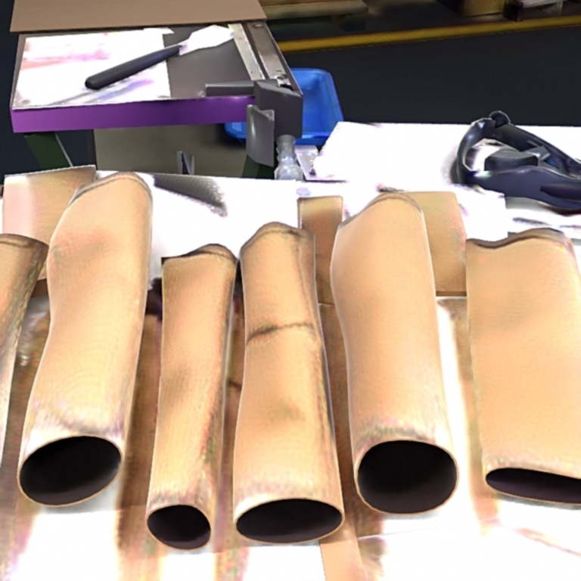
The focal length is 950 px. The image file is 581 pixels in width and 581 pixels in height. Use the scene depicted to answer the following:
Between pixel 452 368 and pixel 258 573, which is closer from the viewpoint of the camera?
pixel 258 573

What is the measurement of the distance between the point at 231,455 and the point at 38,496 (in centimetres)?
14.5

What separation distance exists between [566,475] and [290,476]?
0.655ft

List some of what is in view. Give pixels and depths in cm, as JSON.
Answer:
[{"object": "white blade utensil", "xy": [212, 32], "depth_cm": 119.3}, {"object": "metal rail", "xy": [264, 51], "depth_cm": 116.5}, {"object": "black headset", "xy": [514, 167], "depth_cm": 100.3}, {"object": "brown hollow tube", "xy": [290, 473], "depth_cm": 64.9}]

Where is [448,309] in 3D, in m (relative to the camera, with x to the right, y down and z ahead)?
(0.146, 0.017, 0.878)

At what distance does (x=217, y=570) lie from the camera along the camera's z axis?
645mm

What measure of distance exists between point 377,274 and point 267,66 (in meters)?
0.443

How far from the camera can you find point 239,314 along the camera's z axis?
85.9 cm

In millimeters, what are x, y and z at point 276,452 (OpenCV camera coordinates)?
(-10, 113, 662)

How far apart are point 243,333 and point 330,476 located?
8.34 inches

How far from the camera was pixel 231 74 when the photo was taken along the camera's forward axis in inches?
43.40

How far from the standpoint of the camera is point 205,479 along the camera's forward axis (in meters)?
0.657

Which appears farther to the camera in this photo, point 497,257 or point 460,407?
point 497,257

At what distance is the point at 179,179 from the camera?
98.1cm

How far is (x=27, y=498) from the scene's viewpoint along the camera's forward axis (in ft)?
2.270

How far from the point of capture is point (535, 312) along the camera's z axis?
812mm

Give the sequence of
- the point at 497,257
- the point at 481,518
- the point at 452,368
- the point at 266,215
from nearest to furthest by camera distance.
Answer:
the point at 481,518 → the point at 452,368 → the point at 497,257 → the point at 266,215

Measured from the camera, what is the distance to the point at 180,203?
948 millimetres
